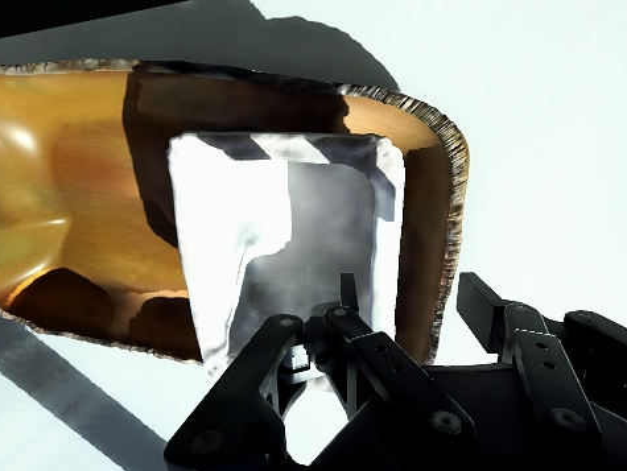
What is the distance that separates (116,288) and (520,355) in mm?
394

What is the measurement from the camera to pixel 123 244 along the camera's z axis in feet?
1.180

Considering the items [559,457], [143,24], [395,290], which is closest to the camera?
[559,457]

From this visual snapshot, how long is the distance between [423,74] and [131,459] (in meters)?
0.595

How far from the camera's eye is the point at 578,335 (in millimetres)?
106

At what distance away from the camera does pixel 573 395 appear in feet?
0.225

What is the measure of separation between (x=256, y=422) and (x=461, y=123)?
26.7cm

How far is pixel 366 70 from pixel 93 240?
1.047 feet

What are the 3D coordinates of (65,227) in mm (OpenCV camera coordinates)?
(-251, -7, 369)

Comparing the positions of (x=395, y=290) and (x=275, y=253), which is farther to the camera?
(x=275, y=253)

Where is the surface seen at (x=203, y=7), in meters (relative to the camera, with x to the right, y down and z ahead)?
(-0.089, -0.191, 0.293)

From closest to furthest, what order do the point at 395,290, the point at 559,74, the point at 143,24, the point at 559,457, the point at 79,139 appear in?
the point at 559,457 < the point at 395,290 < the point at 559,74 < the point at 143,24 < the point at 79,139

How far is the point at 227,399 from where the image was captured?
3.18 inches

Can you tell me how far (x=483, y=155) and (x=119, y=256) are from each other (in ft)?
1.200

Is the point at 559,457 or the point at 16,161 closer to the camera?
the point at 559,457

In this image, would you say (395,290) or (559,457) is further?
(395,290)

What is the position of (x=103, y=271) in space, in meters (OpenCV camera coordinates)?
(-0.219, 0.039, 0.375)

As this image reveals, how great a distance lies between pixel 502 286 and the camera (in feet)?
0.944

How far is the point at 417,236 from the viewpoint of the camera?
270 mm

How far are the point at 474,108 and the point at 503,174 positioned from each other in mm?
59

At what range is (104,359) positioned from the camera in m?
0.437

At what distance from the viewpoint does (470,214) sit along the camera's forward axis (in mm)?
279

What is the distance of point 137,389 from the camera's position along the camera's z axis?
438 mm
